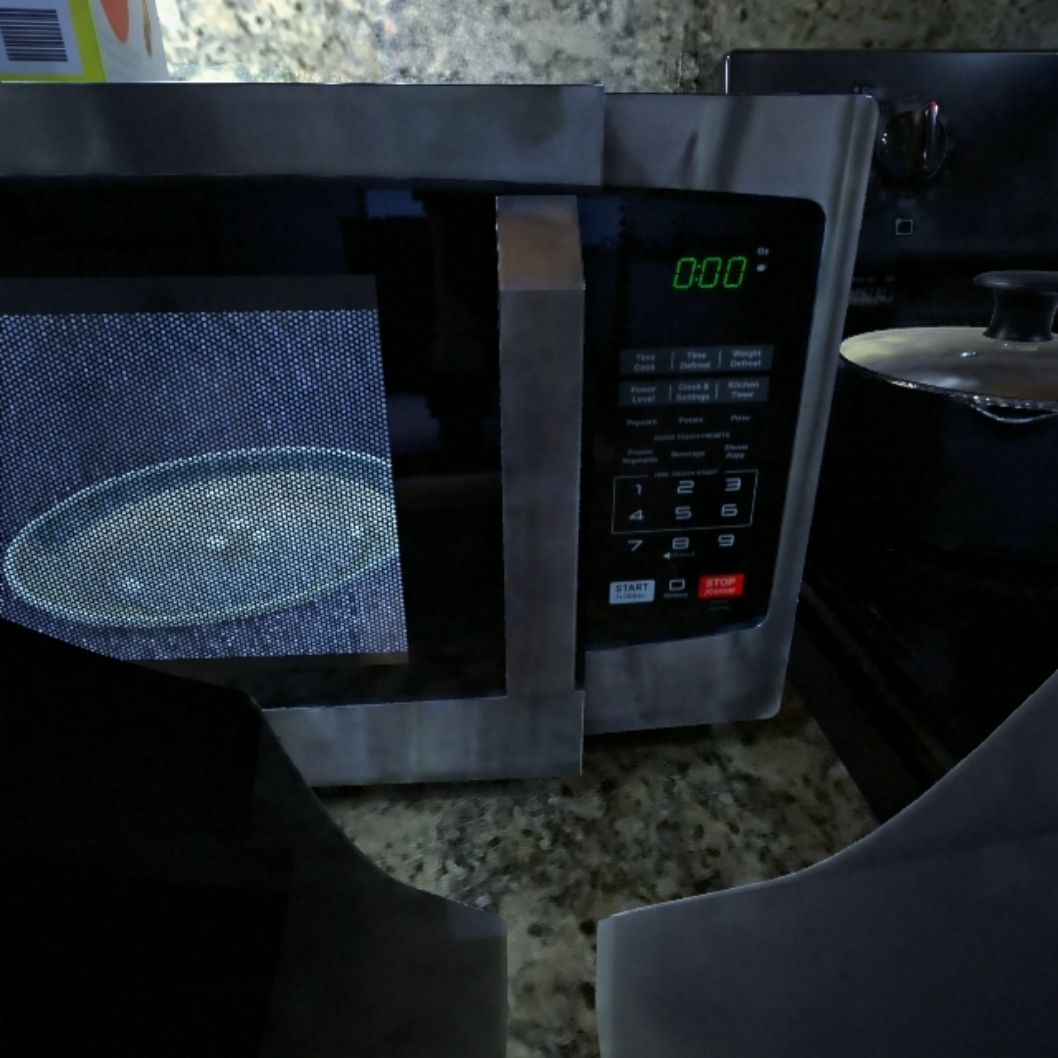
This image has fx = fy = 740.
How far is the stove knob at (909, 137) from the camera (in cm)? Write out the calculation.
Actual size ≈ 5.0 cm
Edge pixels: (902, 112), (922, 181)
Size in pixels = √((922 - 902)² + (181 - 112)²) = 72 px
Distance from the camera = focal length · actual size / size in pixels = 740 · 5.0 / 72 = 51.4 cm
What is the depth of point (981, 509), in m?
0.398
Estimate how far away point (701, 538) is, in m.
0.313
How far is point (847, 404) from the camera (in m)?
0.450
